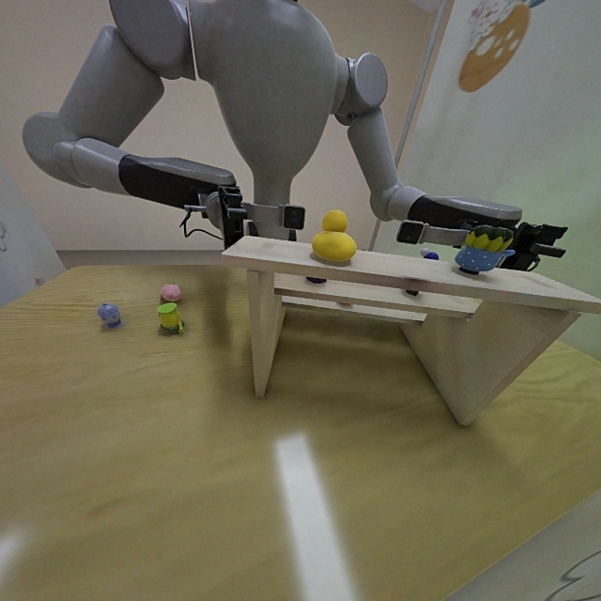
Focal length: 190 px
How far away from the viewer does the spot at (220,97) sit? Use cm. Just the number.
40.6
What's the z-distance of the yellow duck figurine near (345,250) from the camera? Use cm. Just the number.
14.1
which one closer to camera, the spot at (410,454) or the lavender blue figurine near (107,315)?
spot at (410,454)
Check whether the distance from the camera to the spot at (274,353) is below 50 centimetres. Return a boolean.
true
What is the true 3D distance from the yellow duck figurine near (345,250) to the lavender blue figurine near (107,315)? Use cm. Just the number.
35.4
